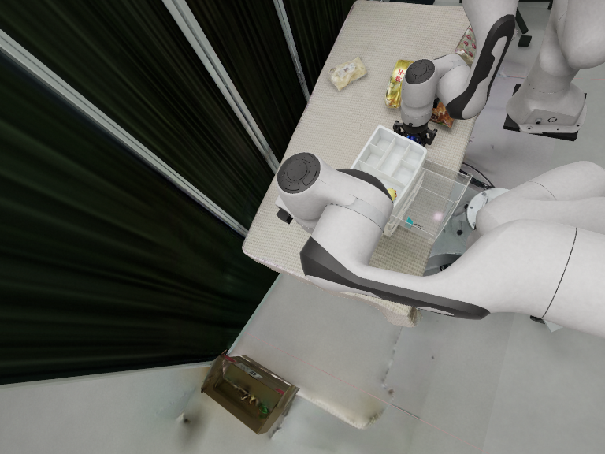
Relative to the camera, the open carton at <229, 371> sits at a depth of 163 centimeters.
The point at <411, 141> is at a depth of 91 centimeters.
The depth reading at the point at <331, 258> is 45 centimeters.
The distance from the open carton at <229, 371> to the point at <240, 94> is 130 centimeters.
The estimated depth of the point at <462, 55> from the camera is 118 centimeters.
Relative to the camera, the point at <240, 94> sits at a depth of 141 centimeters.
